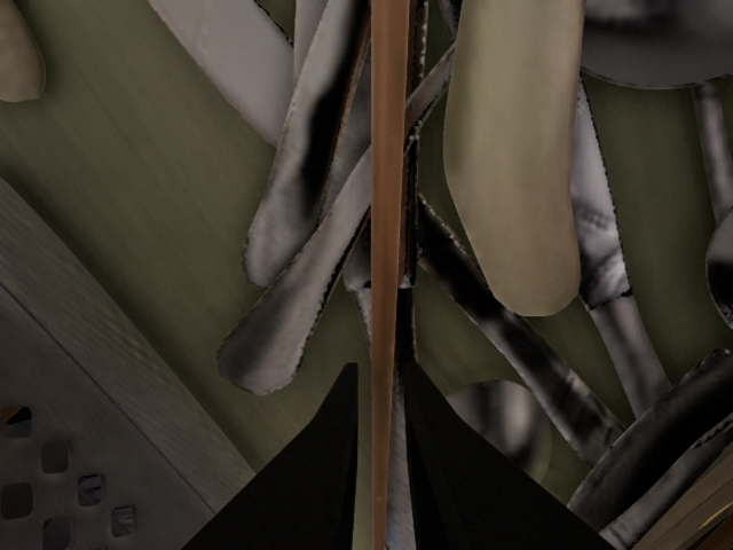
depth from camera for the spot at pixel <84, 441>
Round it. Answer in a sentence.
The spot at pixel <84, 441> sits 0.13 m from the camera.

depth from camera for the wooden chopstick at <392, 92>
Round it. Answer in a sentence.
The wooden chopstick at <392, 92> sits 0.09 m from the camera.

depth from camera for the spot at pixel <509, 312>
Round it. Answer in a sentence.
The spot at pixel <509, 312> sits 0.12 m from the camera.

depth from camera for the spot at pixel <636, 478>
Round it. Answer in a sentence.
The spot at pixel <636, 478> sits 0.14 m from the camera.

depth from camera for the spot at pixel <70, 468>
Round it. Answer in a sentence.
The spot at pixel <70, 468> sits 0.12 m from the camera.

